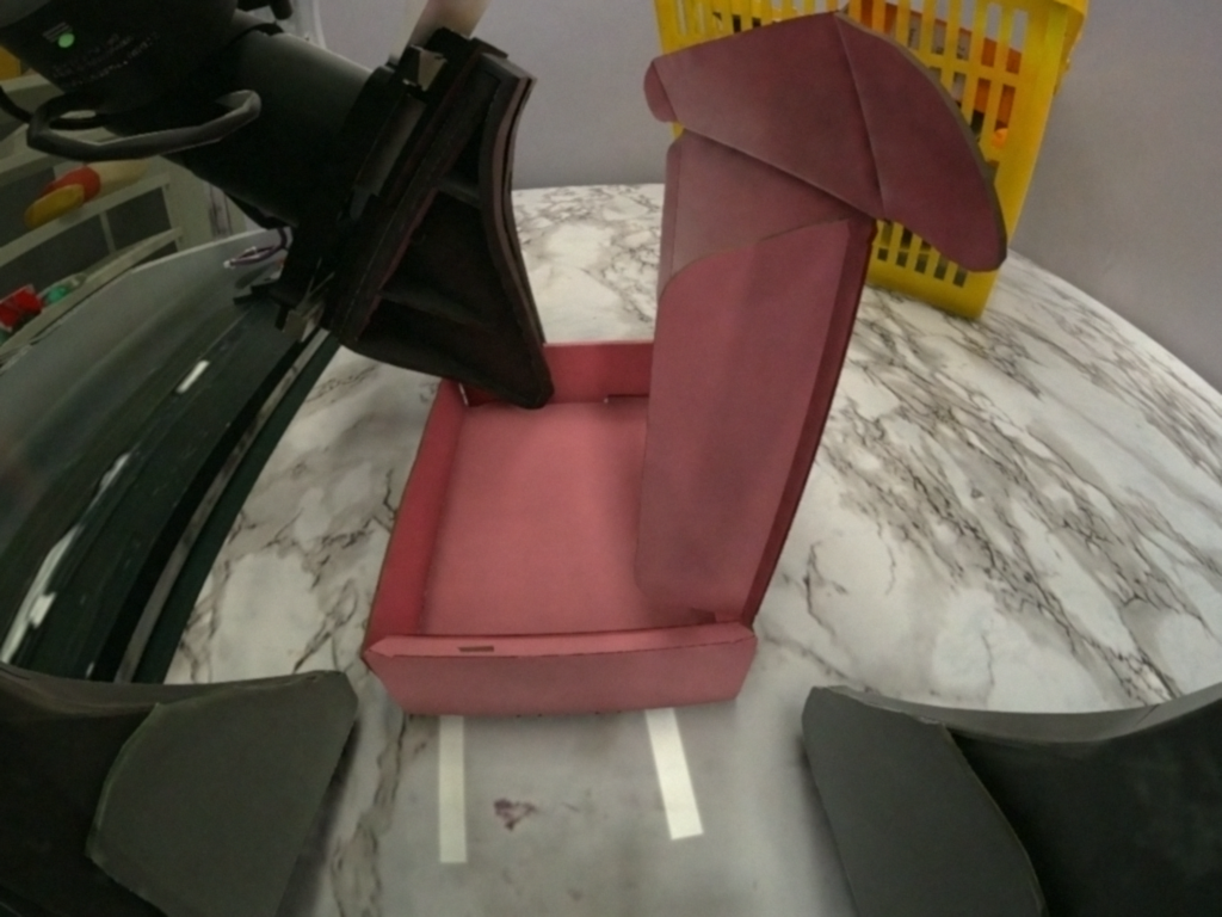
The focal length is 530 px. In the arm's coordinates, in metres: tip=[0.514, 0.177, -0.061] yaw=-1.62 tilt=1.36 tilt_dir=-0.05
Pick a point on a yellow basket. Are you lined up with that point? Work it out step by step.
Yellow basket: pixel (1045, 57)
Going straight down, the gripper lands at: (581, 725)
Error right in the picture ≈ 0.250 m
Error up in the picture ≈ 0.215 m
Picture right, in the arm's axes = (cos(yaw), sin(yaw)) = (cos(-1.62), sin(-1.62)) = (-0.049, -0.999)
Picture up, in the arm's axes = (-sin(yaw), cos(yaw)) = (0.999, -0.049)
Move = error right × picture right + error up × picture up = 0.250 × (-0.049, -0.999) + 0.215 × (0.999, -0.049) = (0.203, -0.260) m
Target = tip + move = (0.514, 0.177) + (0.203, -0.260) = (0.717, -0.083) m
Distance to move = √(0.203² + (-0.260)²) = 0.330 m
Lined up (within 0.02 m)? 0.330 ≥ 0.02, so no
